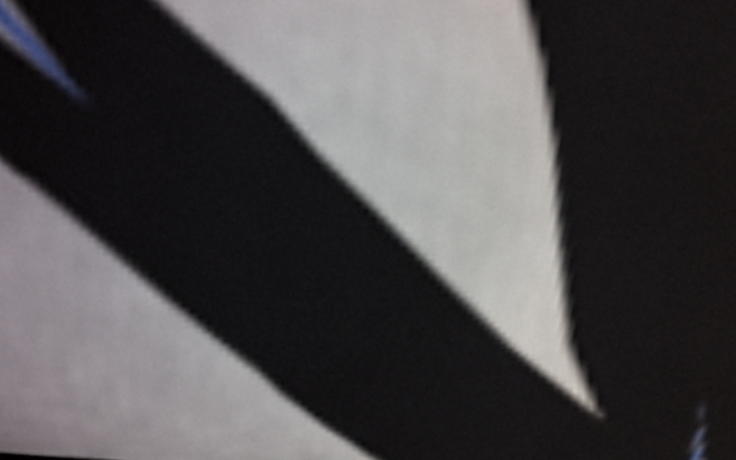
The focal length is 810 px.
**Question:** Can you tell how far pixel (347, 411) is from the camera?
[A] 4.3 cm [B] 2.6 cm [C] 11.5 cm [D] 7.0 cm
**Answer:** [A] 4.3 cm

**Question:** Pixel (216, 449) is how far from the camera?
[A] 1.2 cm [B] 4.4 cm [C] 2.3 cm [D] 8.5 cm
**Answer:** [B] 4.4 cm

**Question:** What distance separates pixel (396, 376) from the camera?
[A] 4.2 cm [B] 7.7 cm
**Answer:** [A] 4.2 cm

